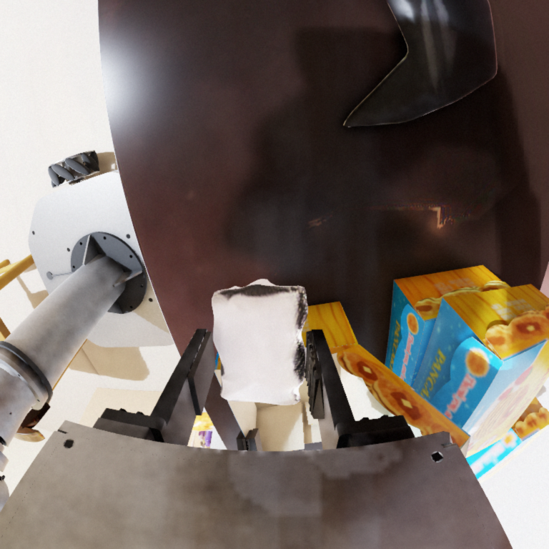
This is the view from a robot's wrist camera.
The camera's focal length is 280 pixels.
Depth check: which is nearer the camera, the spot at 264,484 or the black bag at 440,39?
The spot at 264,484.
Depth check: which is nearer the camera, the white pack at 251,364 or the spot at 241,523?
The spot at 241,523.
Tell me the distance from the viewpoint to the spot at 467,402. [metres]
0.146 m.
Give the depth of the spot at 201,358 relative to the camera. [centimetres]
13.9 cm.
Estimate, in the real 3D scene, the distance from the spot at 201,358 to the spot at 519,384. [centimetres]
22.1 cm.
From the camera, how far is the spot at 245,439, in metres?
0.267 m.
